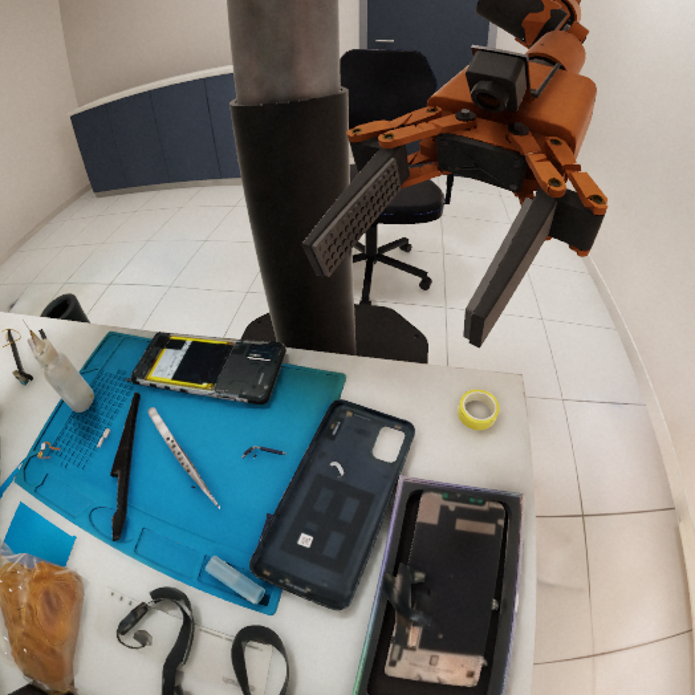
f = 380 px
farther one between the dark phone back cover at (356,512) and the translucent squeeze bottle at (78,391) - the translucent squeeze bottle
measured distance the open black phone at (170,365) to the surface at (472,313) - 339 mm
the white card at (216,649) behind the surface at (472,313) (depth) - 79 mm
